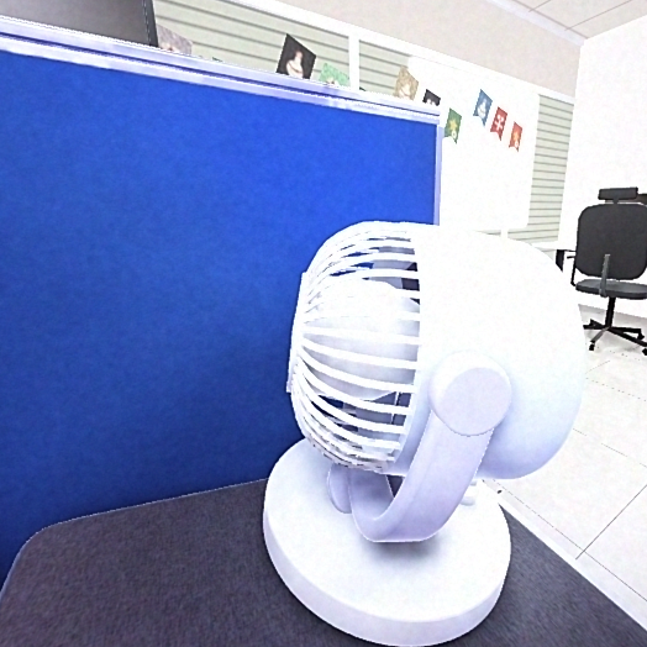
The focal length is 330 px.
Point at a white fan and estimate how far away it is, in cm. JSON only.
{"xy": [424, 552], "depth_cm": 24.6}
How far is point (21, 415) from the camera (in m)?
0.253
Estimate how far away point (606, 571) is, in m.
1.002
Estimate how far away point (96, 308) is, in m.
0.265
